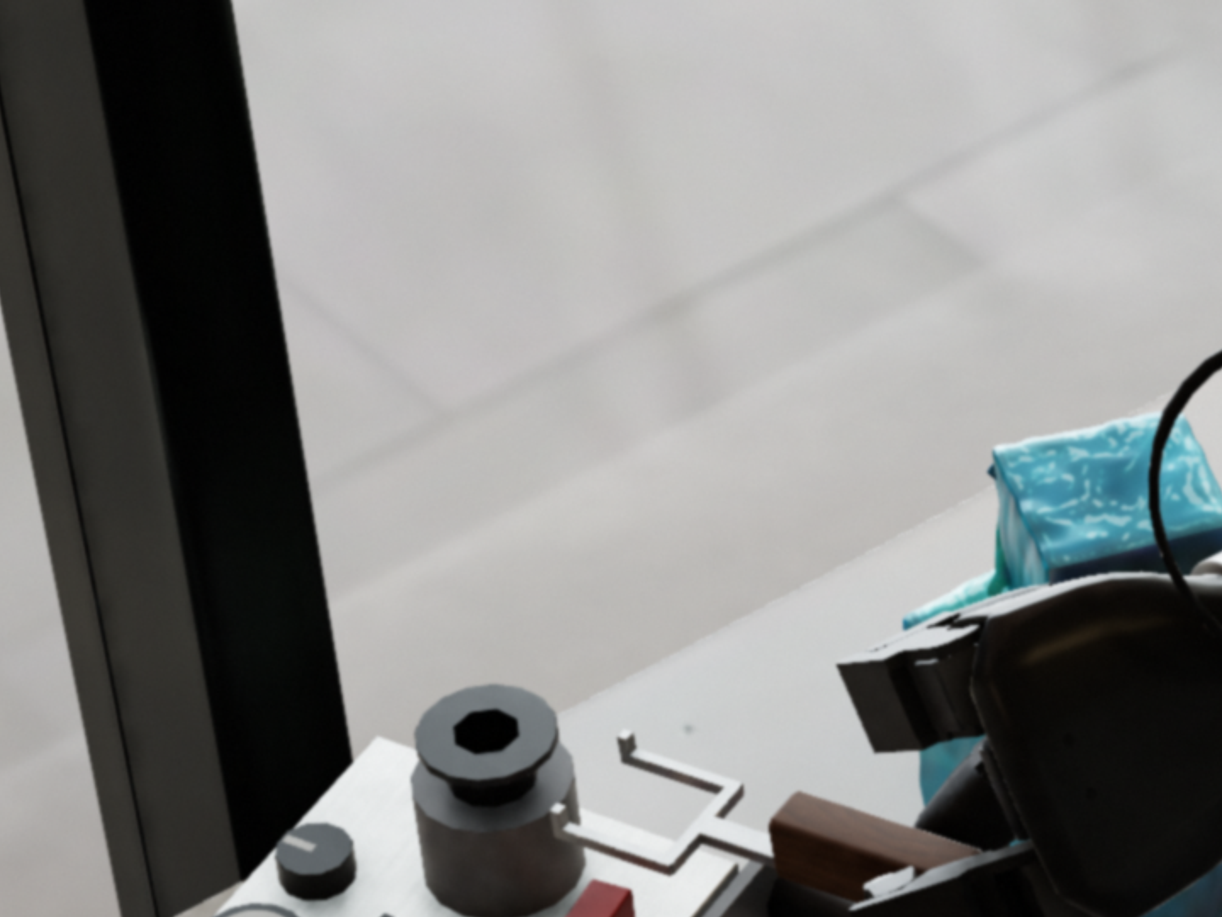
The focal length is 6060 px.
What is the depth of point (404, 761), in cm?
176.4
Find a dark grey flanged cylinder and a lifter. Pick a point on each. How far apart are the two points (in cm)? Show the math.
Dark grey flanged cylinder: at (484, 742), depth ≈ 170.8 cm
Lifter: at (801, 824), depth ≈ 163.1 cm
Gap in the image plane ≈ 8.7 cm
Depth gap = 170.8 − 163.1 = 7.7 cm
Distance = √(gap in the image plane² + depth gap²) = √(8.7² + 7.7²) = 11.6 cm
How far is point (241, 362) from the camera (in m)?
1.828
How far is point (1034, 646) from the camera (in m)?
1.529
